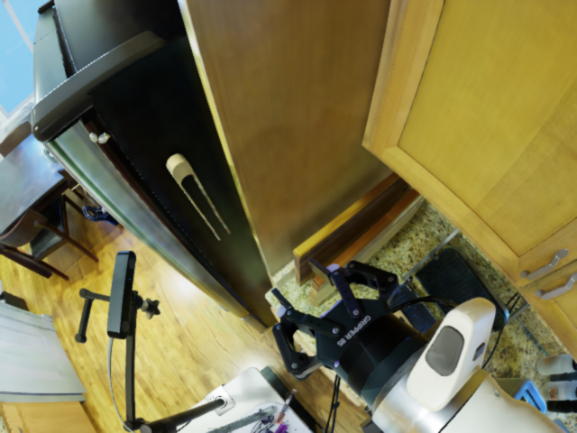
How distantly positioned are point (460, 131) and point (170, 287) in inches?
76.76

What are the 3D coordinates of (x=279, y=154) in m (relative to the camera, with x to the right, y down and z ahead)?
(-0.015, -0.096, 0.449)

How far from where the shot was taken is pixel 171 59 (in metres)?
0.237

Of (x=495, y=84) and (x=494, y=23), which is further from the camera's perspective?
(x=495, y=84)

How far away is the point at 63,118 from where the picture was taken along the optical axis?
0.197m

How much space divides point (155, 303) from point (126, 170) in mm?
392

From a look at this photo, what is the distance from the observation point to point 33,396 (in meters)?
1.028

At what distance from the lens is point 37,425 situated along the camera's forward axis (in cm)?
88.3

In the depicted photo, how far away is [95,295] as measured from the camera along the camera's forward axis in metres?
0.566

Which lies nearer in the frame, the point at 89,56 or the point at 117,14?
the point at 89,56

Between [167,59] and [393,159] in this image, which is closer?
[167,59]

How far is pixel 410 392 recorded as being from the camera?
6.21 inches

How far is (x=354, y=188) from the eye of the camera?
83.0 centimetres

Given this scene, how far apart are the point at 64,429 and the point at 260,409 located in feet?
4.734

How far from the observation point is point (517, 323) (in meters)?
0.836

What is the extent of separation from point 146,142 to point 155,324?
184.4 centimetres

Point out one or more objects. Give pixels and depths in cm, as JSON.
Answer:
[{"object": "chair", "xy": [39, 228], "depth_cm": 140.0}, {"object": "fridge door", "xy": [95, 172], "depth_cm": 26.3}]

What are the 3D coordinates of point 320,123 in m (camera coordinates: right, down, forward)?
(0.053, -0.154, 0.463)
